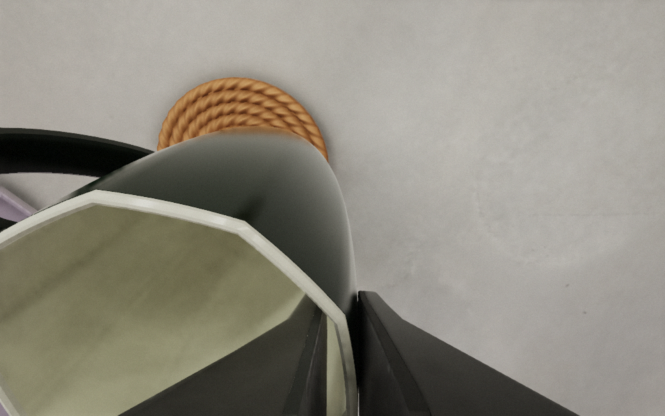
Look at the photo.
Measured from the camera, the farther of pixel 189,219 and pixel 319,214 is pixel 319,214.
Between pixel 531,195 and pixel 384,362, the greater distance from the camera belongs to pixel 531,195.
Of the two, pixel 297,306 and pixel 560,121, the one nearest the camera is pixel 297,306.
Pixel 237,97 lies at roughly 0.213 m from the camera.
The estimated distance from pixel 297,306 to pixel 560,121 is 0.199 m.
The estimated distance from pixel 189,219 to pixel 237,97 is 0.161 m.
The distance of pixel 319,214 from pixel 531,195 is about 0.183 m.
